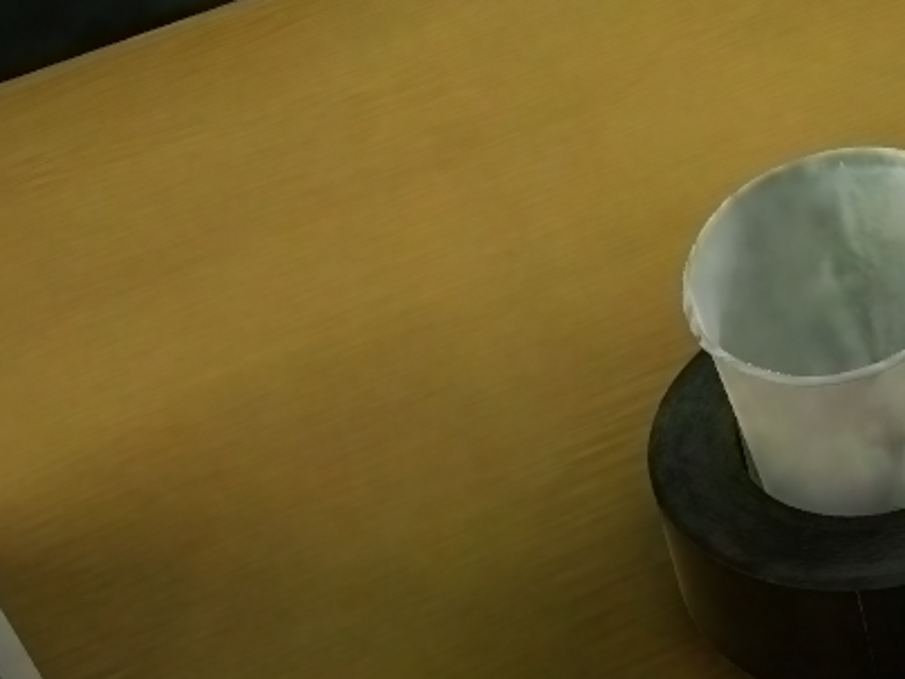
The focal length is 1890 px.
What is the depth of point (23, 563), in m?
0.63
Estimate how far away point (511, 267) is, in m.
0.71
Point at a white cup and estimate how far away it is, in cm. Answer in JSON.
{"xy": [820, 305], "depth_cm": 56.7}
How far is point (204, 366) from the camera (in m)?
0.70
